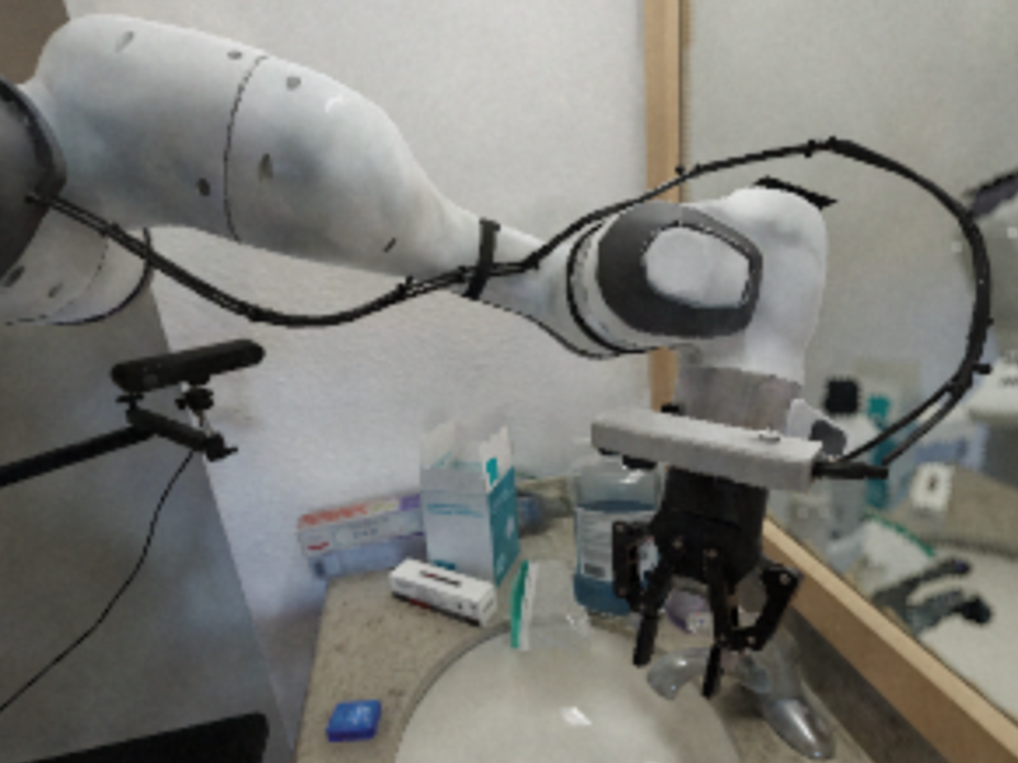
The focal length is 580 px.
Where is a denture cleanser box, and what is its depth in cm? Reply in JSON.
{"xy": [460, 537], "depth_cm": 82.1}
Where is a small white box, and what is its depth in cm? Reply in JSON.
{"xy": [421, 582], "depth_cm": 80.1}
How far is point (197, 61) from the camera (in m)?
0.300
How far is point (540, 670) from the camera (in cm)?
79.3
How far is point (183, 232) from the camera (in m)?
0.781
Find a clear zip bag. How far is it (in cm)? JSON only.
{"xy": [547, 596], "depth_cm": 80.3}
